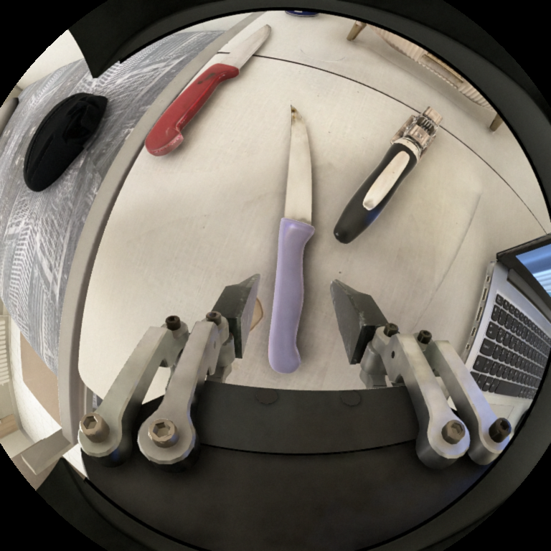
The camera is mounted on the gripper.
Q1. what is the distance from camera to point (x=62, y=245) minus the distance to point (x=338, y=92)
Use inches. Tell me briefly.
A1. Approximately 4.5 in.

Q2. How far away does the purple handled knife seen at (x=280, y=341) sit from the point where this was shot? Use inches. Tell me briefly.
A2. Maybe 6.0 in.

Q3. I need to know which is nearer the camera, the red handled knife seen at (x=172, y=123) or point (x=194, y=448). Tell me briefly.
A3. point (x=194, y=448)

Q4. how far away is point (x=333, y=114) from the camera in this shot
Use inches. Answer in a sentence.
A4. It's roughly 6.7 in from the lens.

